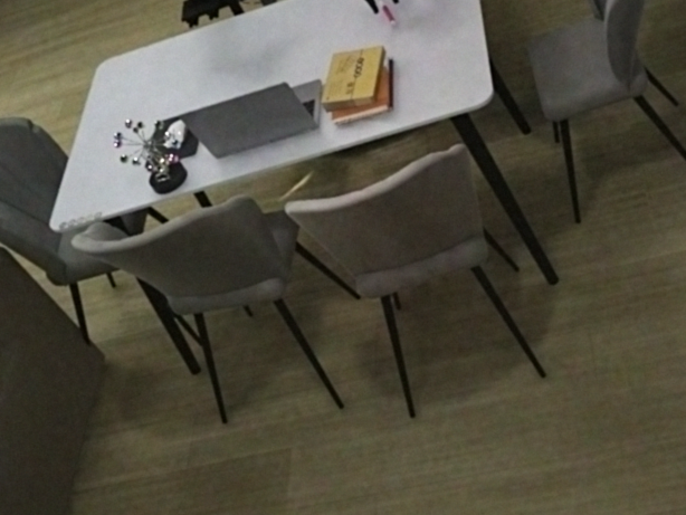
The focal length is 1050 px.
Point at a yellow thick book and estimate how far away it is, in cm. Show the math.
Location: (359, 86)
Endpoints: (325, 84), (382, 74)
Span in the image = √((382 - 325)² + (84 - 74)²) = 58 px
Actual span ≈ 15.0 cm
Distance = focal length × actual span / span in the image = 1050 × 15.0 / 58 = 271.6 cm
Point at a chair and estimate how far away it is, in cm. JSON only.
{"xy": [424, 207], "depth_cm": 238.8}
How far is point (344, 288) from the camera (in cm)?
323.3
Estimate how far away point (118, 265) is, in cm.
255.5
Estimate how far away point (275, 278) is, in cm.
281.4
